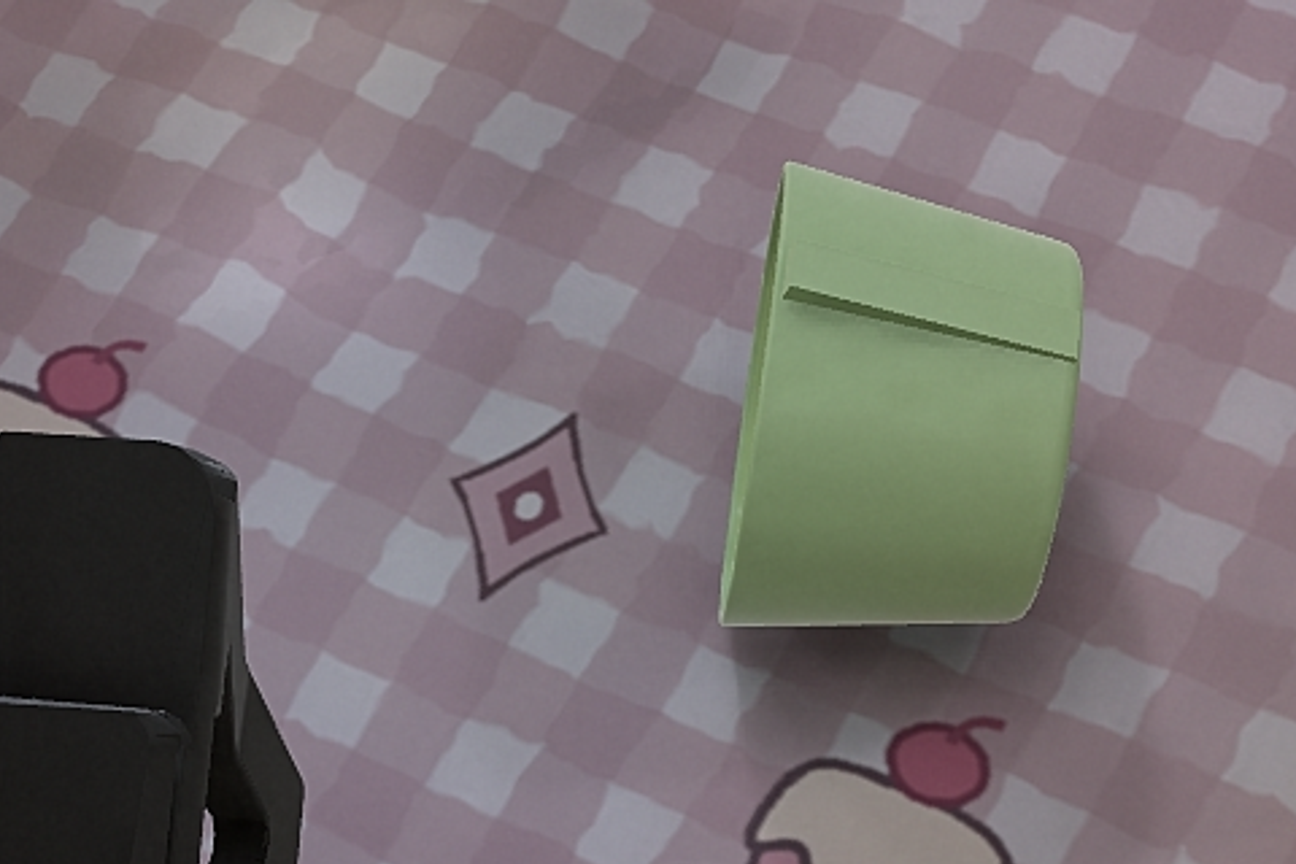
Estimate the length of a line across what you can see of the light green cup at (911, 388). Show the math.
Physical span ≈ 5.8 cm
Edge pixels: (878, 623), (938, 205)
Span in the image = sqrt((938 - 878)^2 + (623 - 205)^2) = 422 px
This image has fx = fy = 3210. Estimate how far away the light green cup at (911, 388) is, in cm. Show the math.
Depth = focal length * physical span / span in the image = 3210 * 5.8 / 422 = 44.1 cm
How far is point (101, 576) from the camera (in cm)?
25.7
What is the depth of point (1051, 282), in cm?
43.0
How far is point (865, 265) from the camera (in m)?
0.421
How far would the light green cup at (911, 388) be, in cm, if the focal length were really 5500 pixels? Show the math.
Depth = focal length * physical span / span in the image = 5500 * 5.8 / 422 = 75.6 cm
